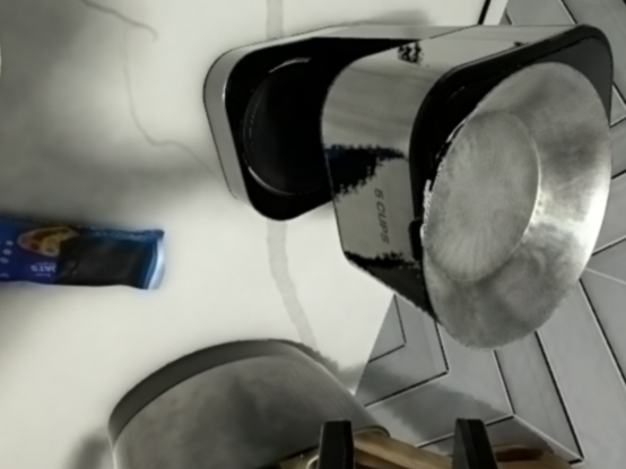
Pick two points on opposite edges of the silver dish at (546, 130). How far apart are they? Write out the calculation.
Physical size ≈ 13.3 cm
Opposite edges: (466, 346), (561, 63)
Size in pixels = √((561 - 466)² + (346 - 63)²) = 299 px
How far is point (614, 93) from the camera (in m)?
0.496
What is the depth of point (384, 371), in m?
0.595
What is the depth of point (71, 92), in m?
0.357
